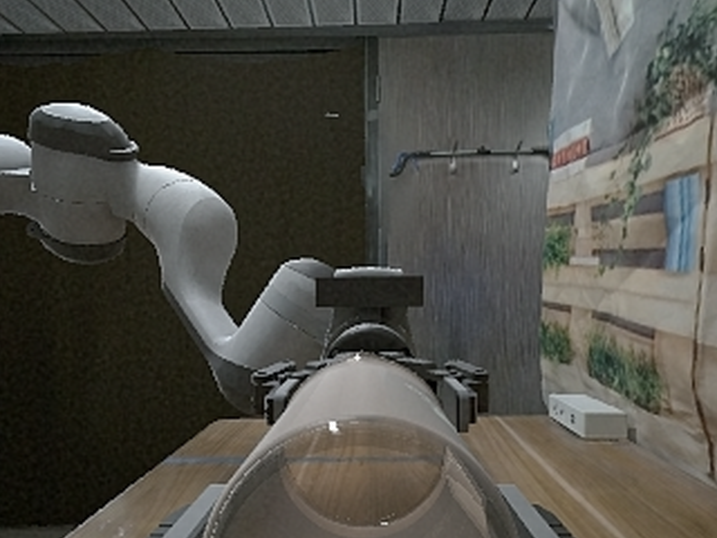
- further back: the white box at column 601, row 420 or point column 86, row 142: The white box at column 601, row 420
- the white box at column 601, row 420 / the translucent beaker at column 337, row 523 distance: 72.4 cm
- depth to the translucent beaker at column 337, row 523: 7.8 cm
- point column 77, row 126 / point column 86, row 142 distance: 1.9 cm
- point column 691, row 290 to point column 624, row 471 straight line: 25.4 cm
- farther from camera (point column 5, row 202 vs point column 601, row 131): Point column 601, row 131
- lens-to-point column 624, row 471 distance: 52.5 cm
